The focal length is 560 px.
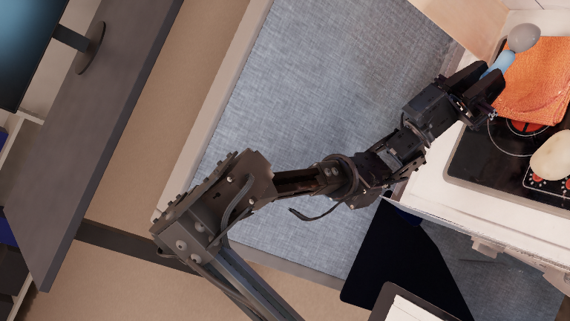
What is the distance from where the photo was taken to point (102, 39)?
6.022 feet

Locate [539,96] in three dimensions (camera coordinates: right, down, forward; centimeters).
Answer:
(27.9, -7.0, 61.8)

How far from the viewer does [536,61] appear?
640 millimetres

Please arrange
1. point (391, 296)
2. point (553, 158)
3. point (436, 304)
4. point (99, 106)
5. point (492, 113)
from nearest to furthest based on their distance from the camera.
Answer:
point (553, 158) < point (492, 113) < point (391, 296) < point (436, 304) < point (99, 106)

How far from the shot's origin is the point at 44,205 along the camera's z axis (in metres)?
1.644

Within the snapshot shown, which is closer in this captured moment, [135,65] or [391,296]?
[391,296]

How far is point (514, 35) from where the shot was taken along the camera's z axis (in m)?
0.608

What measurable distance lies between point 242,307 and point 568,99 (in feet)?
1.366

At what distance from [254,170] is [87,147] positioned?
124.2 centimetres

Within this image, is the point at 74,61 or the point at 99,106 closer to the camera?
the point at 99,106

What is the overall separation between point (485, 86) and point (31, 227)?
1458 mm

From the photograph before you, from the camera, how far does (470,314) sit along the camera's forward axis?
3.232ft

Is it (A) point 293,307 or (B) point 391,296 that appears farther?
(A) point 293,307

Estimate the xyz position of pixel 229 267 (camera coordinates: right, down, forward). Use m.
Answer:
(-0.039, 0.075, 0.396)

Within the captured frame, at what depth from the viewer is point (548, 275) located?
70.1 cm

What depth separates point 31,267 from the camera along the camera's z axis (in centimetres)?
151.8

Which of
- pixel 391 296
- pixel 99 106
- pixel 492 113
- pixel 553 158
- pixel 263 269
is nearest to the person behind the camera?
pixel 553 158

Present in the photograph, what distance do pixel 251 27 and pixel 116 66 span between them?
1.040 meters

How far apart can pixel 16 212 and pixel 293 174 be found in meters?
1.629

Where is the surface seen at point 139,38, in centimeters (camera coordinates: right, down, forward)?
(-39.5, -33.2, 153.6)

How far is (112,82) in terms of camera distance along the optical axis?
1577mm

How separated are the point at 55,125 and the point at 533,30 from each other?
1660 millimetres

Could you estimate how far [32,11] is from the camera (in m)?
1.760
